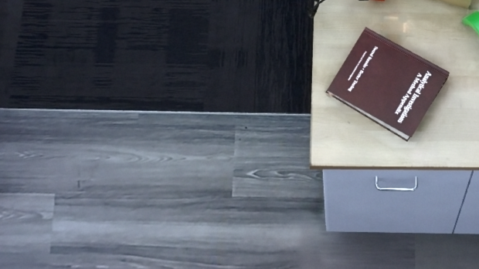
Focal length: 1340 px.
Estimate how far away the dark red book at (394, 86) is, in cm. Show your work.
Actual size ~ 23.9 cm
Opposite edges: (346, 57), (428, 107)
Size in the image = sqrt((428 - 346)**2 + (107 - 57)**2) = 96 px
Depth = focal length * actual size / size in the image = 1340 * 23.9 / 96 = 333.6 cm
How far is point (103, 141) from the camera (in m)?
4.224
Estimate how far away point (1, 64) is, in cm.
432.2
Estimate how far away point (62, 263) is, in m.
4.080
